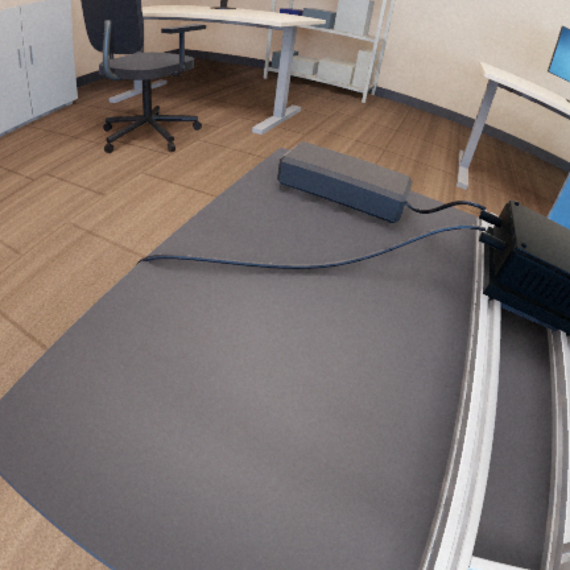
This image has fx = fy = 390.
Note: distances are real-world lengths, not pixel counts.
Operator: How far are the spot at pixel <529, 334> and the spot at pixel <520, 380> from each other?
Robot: About 0.060 m
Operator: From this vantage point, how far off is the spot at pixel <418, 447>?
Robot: About 0.213 m
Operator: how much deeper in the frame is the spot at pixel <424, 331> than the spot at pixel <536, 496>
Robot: About 0.096 m
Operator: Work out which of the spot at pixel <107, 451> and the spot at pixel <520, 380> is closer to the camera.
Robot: The spot at pixel <107, 451>
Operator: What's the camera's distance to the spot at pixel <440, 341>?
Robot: About 0.279 m
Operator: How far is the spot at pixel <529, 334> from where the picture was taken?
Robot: About 0.296 m
